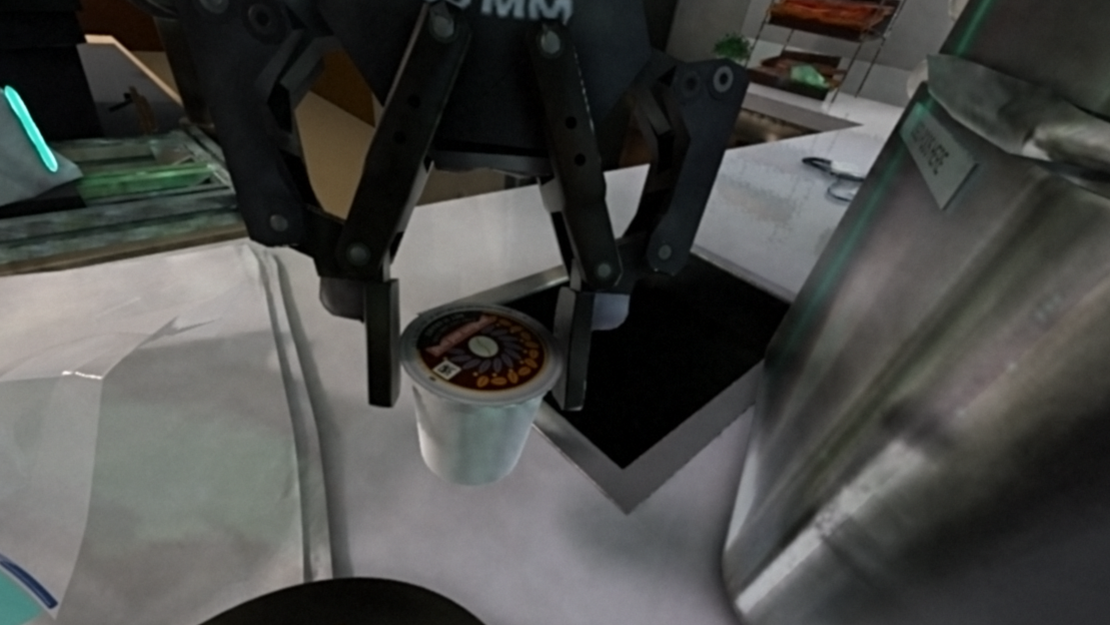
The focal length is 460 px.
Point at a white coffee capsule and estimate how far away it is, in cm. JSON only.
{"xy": [516, 362], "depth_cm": 13.8}
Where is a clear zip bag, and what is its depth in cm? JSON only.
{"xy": [1, 417], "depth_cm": 14.1}
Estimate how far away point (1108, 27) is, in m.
0.091
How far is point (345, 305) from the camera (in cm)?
12.6
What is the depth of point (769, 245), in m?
0.476
